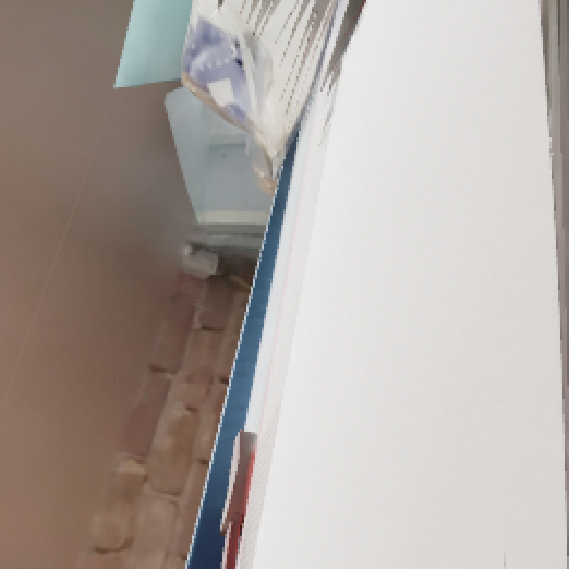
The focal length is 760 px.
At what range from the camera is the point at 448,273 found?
224mm

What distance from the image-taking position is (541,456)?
5.40 inches

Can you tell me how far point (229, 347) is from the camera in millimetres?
2069

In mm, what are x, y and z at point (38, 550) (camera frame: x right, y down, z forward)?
(-508, 566, 1661)

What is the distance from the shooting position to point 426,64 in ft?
1.094

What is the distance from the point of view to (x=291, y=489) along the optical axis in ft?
1.228

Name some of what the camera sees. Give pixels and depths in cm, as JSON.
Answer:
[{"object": "flat sheet", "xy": [434, 53], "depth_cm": 32.2}]

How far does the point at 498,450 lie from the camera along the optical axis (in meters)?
0.157

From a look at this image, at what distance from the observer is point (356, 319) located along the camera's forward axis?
33.3cm

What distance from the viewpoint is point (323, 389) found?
362 millimetres
